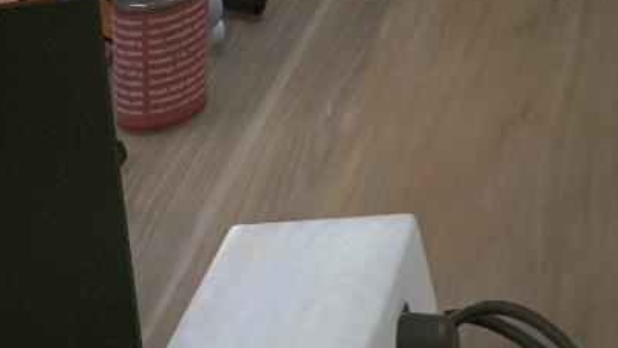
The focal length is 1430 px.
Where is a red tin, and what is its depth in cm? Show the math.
Position in the image: (142, 98)
Edge pixels: (113, 49), (208, 49)
Size in pixels = 208 - 113 = 95 px
Real size ≈ 6.4 cm
Distance from the camera = focal length × real size / size in pixels = 1430 × 6.4 / 95 = 96.3 cm
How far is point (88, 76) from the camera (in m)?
0.679
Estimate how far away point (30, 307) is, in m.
0.709
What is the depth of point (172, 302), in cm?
80.8
